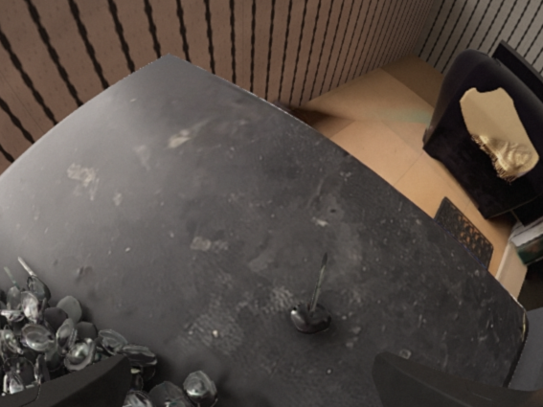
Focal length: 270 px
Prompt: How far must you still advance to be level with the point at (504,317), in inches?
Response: Looks like 3.1 in.

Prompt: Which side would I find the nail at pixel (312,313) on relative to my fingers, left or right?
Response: Right, no doubt.

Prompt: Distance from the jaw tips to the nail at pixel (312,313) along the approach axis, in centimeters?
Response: About 8.4 cm, forward only.

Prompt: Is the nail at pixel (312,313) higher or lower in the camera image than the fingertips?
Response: The nail at pixel (312,313) is higher in the camera image.

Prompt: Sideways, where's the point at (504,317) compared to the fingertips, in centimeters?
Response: 25.9 cm right, approximately.

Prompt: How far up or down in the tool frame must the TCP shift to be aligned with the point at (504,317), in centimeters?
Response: It's 6.0 cm down.

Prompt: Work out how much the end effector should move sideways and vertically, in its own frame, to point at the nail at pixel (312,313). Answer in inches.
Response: Go 1.7 in right and 0.7 in down.

